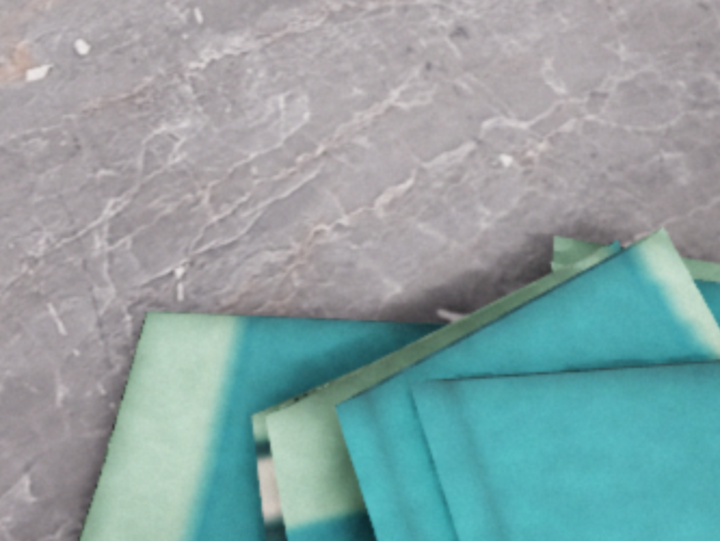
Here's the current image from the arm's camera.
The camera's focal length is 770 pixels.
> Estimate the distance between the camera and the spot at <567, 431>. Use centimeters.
Around 13.4 cm
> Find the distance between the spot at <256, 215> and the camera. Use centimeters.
Around 19.1 cm
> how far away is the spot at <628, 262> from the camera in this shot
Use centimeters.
Around 16.0 cm
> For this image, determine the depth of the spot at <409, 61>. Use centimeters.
Around 21.5 cm
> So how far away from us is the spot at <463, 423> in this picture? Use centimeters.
Around 13.2 cm
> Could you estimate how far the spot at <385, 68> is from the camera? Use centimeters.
Around 21.4 cm
